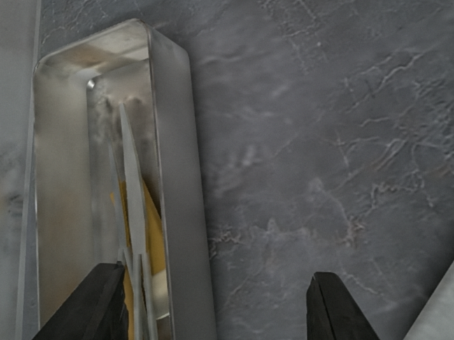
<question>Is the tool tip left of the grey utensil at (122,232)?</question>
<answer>No</answer>
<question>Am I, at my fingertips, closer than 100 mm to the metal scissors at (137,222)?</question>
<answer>No</answer>
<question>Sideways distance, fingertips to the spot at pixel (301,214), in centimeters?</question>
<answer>It comes to 3.1 cm to the right.</answer>
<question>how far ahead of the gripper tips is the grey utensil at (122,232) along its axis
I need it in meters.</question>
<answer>0.097 m or so.</answer>
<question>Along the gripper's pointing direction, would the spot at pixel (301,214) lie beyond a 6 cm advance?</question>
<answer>Yes</answer>
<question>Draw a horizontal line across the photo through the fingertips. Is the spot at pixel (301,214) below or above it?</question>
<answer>In the photo, the spot at pixel (301,214) is above the fingertips.</answer>
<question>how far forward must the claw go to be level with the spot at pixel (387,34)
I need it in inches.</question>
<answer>Estimated 4.7 in.</answer>
